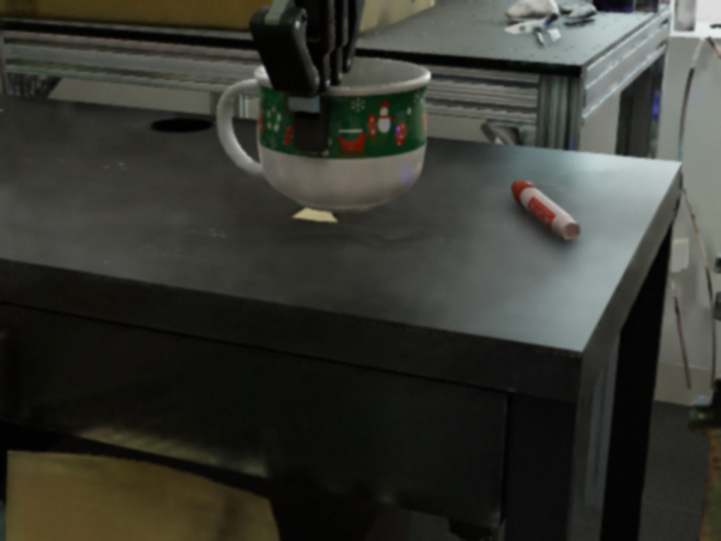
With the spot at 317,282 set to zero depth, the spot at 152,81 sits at fifty-four centimetres.
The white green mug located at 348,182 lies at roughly seventy-three centimetres from the camera.
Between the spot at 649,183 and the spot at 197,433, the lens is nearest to the spot at 197,433.
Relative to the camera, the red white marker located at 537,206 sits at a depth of ninety-one centimetres.
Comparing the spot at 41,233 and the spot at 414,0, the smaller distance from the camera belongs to the spot at 41,233.
